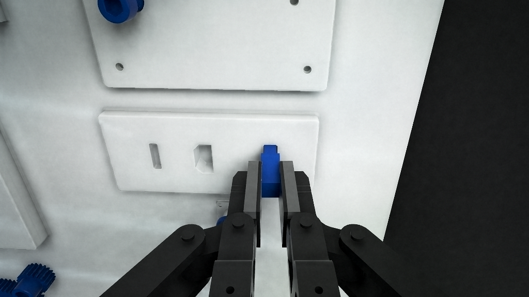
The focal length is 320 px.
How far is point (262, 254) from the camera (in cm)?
22.5
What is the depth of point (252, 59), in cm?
14.9
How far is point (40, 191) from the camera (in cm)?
20.6
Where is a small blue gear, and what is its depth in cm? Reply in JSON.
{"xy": [32, 276], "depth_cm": 23.4}
